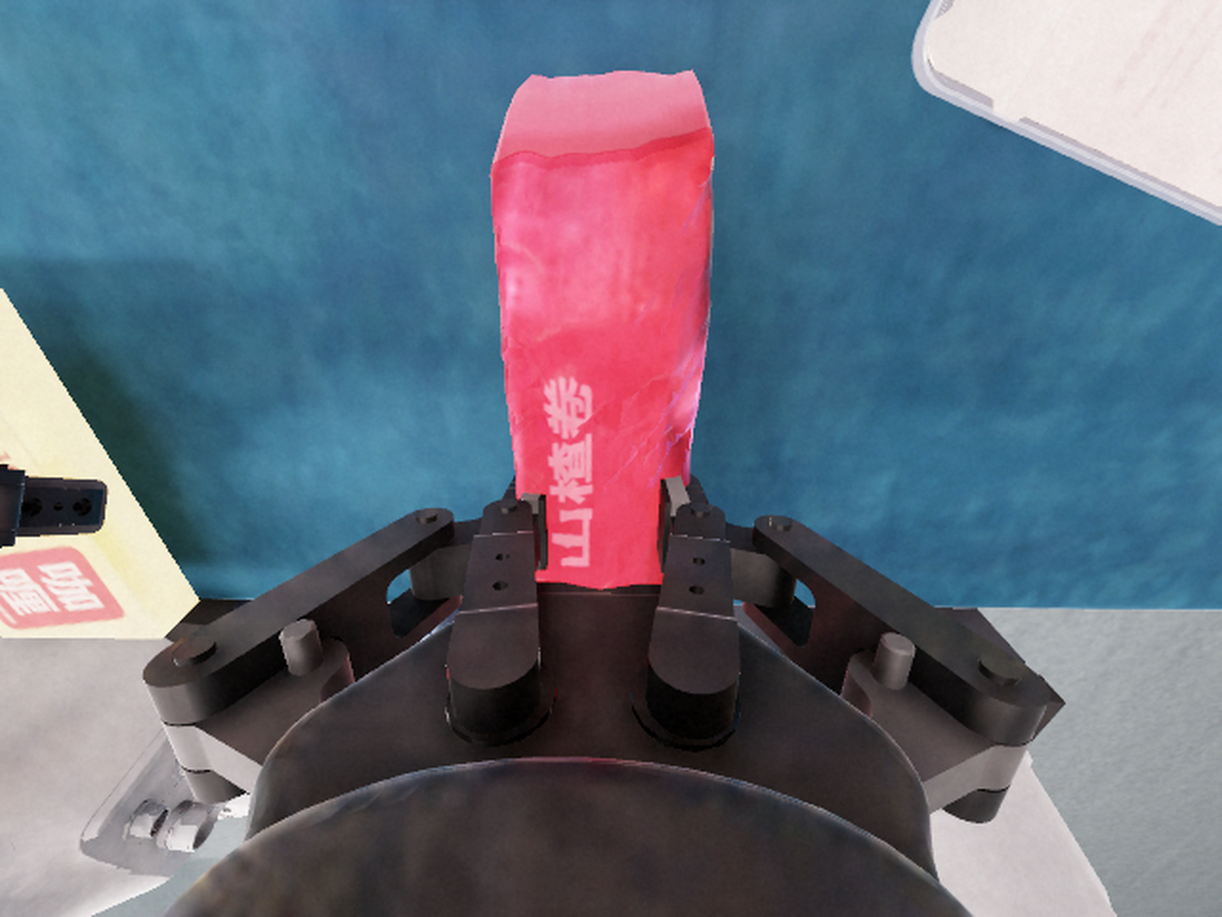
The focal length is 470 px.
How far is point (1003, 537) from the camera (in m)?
0.248
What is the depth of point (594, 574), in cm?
13.7
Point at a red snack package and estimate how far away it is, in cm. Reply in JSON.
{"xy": [596, 459], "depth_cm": 12.4}
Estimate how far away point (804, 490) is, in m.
0.236
